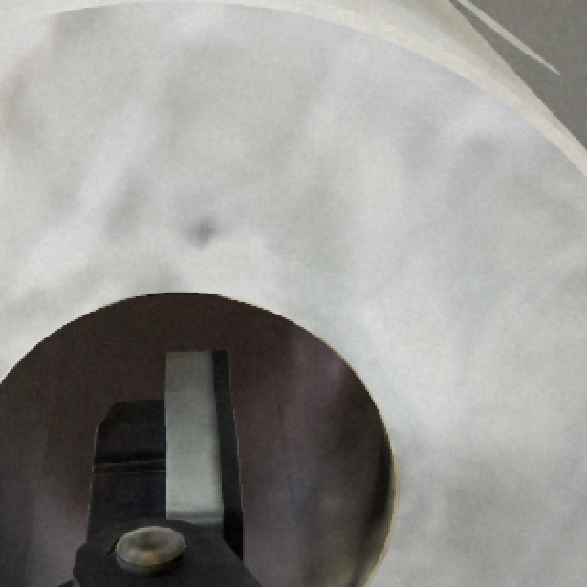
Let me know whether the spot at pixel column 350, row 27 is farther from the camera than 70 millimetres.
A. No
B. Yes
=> B.
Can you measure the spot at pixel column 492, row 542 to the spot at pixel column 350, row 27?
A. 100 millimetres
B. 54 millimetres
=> B.
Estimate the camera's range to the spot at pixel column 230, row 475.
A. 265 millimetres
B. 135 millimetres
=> B.
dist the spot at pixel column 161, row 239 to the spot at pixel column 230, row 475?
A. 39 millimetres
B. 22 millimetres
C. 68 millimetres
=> B.
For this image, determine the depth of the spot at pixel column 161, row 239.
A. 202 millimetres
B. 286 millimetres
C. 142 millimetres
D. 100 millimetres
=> C.
